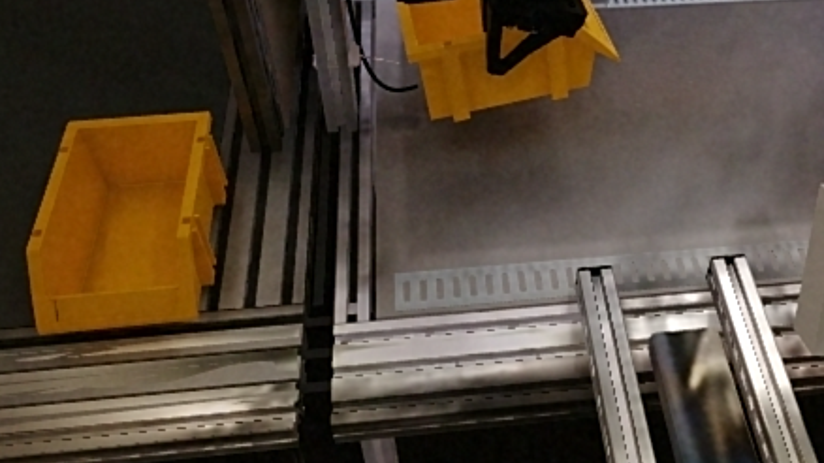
Q1. Let's figure out how wide the yellow bin @ (115, 273) is. Round it.
A1. Approximately 0.14 m

Q2. Find the distance between the yellow bin @ (115, 273) and the camera. Round it.
A2. Approximately 0.77 m

